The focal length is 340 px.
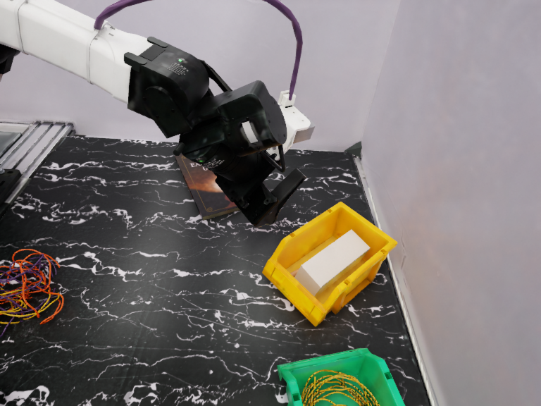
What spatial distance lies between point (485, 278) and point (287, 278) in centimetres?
25.5

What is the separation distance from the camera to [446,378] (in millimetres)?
445

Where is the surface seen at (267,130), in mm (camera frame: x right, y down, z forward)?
(-3, -77, 361)

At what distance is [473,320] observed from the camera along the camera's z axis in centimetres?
40.2

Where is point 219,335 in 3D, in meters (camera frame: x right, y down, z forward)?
(-0.074, 0.192, 0.498)

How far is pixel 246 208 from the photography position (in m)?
0.491

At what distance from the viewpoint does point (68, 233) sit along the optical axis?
61.3 centimetres

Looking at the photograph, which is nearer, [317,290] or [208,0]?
[317,290]

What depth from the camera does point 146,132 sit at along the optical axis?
2.898 ft

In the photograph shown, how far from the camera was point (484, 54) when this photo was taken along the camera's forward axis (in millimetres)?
403

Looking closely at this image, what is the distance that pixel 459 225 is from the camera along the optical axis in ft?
1.431

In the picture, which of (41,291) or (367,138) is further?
(367,138)

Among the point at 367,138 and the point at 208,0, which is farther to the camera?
the point at 367,138

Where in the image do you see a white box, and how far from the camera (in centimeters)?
[323,262], 53.5 centimeters

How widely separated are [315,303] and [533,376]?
249mm

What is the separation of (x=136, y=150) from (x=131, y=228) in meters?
0.248

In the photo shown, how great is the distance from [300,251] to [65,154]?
0.578 meters

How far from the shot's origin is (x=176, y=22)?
706 millimetres
